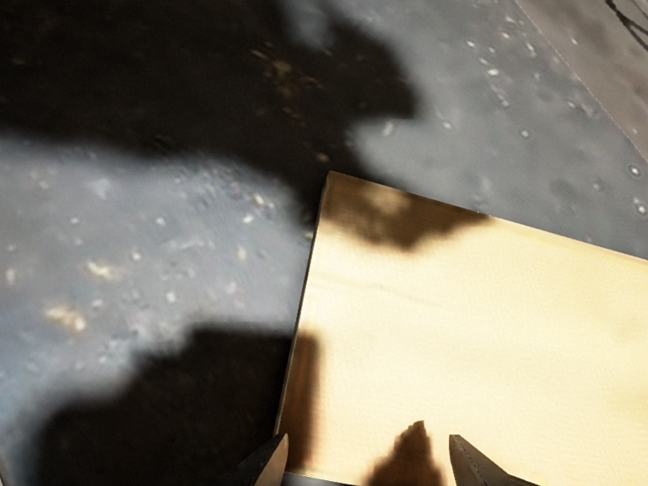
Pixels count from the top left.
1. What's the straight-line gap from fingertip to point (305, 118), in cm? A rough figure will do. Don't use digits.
fifteen centimetres
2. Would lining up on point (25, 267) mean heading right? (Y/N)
N
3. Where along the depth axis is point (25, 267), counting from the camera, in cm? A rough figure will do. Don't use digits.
fourteen centimetres
